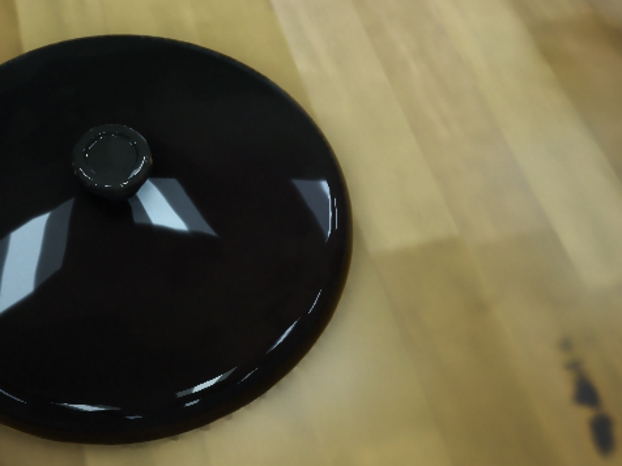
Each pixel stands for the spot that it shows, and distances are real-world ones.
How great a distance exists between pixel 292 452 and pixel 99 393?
0.05 m

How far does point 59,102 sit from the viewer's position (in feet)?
0.66

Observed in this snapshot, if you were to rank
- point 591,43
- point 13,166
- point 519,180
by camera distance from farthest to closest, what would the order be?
point 591,43 > point 519,180 > point 13,166

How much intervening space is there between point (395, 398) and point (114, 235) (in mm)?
79

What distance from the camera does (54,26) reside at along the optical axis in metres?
0.24

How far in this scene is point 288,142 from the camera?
0.672 ft

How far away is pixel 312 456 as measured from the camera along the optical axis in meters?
0.17

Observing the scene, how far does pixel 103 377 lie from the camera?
0.17 metres

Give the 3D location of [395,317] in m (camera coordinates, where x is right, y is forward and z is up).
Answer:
(0.022, 0.193, -0.022)

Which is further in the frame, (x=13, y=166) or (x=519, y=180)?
(x=519, y=180)

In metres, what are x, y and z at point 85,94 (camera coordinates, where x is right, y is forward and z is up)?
(-0.061, 0.204, 0.038)

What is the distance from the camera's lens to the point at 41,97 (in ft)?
0.67

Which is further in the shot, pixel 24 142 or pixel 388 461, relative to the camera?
pixel 24 142

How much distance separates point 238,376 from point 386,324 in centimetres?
4.1

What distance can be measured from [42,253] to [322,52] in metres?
0.11

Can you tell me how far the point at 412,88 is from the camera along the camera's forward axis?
234 mm

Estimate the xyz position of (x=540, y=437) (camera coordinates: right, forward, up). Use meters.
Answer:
(0.055, 0.179, -0.049)

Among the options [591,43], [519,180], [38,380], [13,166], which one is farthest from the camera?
[591,43]

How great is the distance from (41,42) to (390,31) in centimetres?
11.1

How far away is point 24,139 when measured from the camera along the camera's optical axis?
0.20 meters

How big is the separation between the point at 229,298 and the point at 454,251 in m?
0.06

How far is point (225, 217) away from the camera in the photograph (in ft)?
0.62

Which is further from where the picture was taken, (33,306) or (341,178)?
(341,178)
